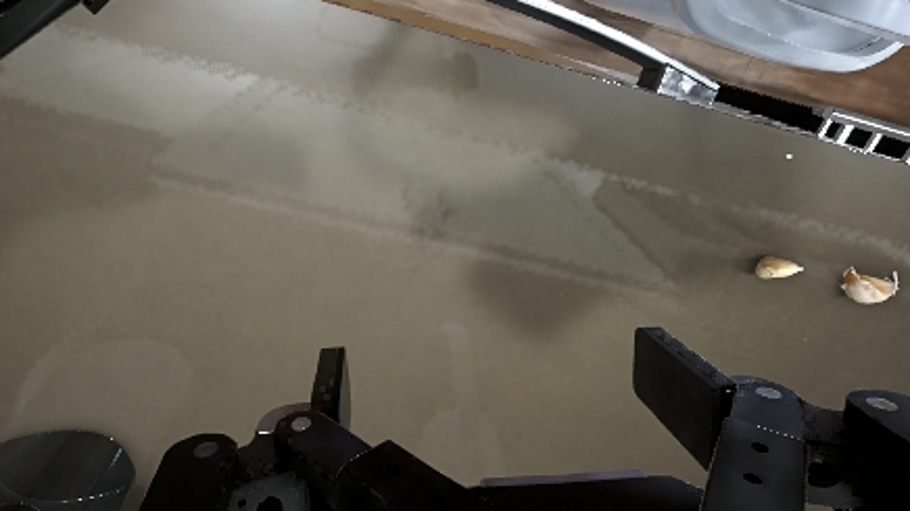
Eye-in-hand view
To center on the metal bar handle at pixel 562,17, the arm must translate right.
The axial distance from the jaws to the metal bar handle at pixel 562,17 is 29 cm.
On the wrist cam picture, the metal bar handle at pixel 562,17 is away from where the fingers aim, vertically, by 15 cm up.
